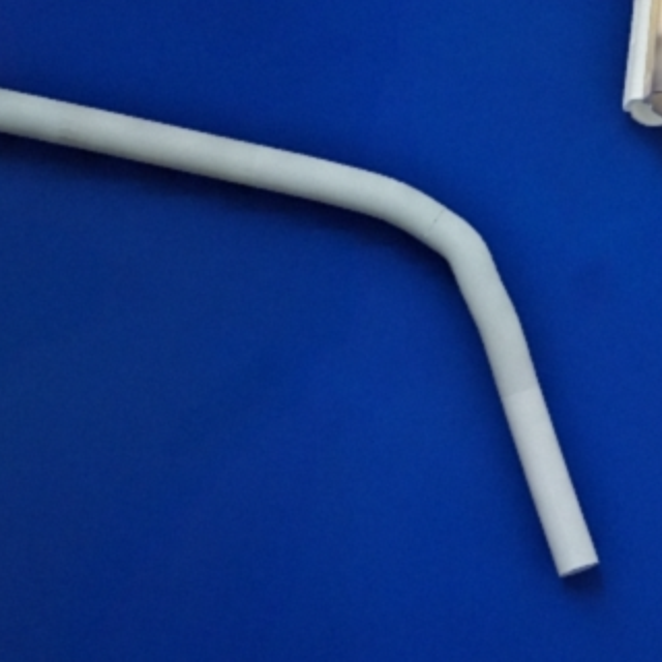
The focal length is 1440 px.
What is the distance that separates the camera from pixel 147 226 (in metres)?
0.28

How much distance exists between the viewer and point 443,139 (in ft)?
0.92

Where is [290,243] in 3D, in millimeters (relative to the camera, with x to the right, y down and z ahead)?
(-8, -17, 277)

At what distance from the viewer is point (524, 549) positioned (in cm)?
27.0

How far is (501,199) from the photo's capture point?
28.0cm

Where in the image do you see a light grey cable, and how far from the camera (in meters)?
(52, 127), 0.267 meters

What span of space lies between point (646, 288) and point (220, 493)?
0.296 feet

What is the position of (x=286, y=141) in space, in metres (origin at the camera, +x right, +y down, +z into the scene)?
(-0.009, -0.037, 0.280)

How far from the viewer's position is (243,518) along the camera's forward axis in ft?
0.88

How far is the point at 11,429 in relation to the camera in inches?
10.62

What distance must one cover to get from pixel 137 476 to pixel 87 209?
0.05 m

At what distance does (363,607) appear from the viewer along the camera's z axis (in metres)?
0.27

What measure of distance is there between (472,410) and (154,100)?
8.5 cm

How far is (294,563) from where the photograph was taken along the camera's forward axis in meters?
0.27

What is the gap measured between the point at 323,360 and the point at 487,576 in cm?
5.0
